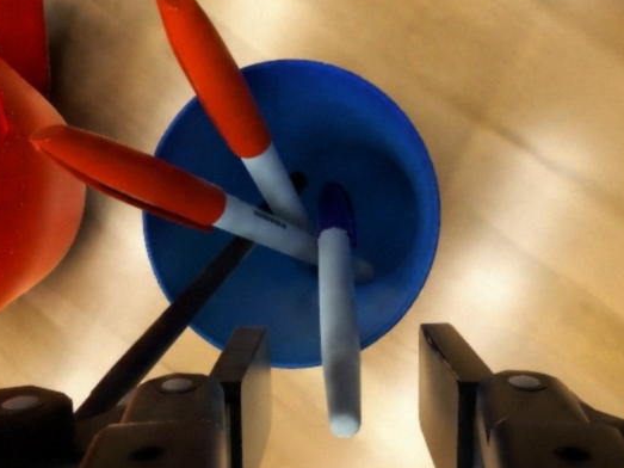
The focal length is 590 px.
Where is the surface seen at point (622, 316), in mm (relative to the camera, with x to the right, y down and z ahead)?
(119, 32, 225)

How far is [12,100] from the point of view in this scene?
0.702 ft

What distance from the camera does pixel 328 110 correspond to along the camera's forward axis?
0.195 meters

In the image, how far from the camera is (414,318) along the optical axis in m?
0.243

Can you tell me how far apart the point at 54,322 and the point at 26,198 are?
91 mm

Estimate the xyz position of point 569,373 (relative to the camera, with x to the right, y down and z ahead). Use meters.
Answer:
(0.101, 0.054, 0.230)

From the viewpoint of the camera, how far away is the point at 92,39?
0.275m

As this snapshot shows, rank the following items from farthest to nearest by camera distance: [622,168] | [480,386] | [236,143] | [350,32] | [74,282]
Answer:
[74,282], [350,32], [622,168], [236,143], [480,386]

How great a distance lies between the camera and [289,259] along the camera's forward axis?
248mm

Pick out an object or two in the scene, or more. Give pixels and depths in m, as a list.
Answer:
- thin light gray pen [346, 377]: 0.129 m
- red capped white marker [263, 171]: 0.176 m
- black pen [187, 307]: 0.156 m
- white orange-red pen [239, 217]: 0.177 m

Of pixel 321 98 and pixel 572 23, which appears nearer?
pixel 321 98

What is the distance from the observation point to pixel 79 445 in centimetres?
7.4

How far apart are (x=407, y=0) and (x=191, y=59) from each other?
13.6 cm

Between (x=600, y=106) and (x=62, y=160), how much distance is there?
19.2 cm

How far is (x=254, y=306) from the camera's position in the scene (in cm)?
19.4

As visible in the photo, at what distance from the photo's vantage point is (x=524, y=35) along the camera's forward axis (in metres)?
0.230

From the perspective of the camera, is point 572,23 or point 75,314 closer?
point 572,23

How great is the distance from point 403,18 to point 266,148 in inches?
4.31
